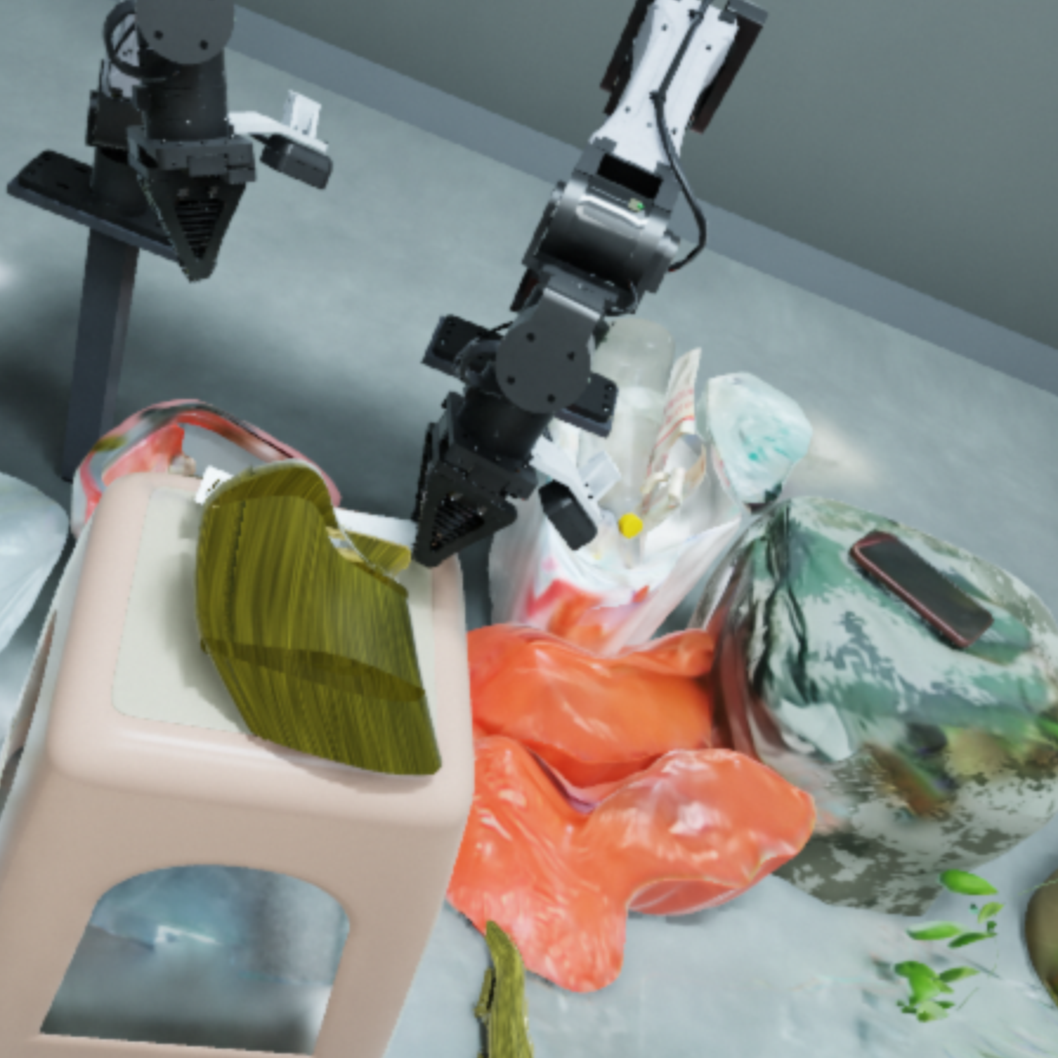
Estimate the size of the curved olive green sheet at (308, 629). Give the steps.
Actual size ~ 18.7 cm
Endpoints: (283, 460), (328, 760)
Size in pixels = sqrt((328 - 283)**2 + (760 - 460)**2) = 303 px
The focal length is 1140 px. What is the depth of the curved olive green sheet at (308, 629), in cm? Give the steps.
Distance from the camera = focal length * actual size / size in pixels = 1140 * 18.7 / 303 = 70.4 cm
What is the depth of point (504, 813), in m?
1.21
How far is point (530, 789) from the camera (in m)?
1.21
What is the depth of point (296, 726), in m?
0.70
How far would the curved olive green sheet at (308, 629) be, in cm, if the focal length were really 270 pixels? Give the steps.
Distance from the camera = focal length * actual size / size in pixels = 270 * 18.7 / 303 = 16.7 cm
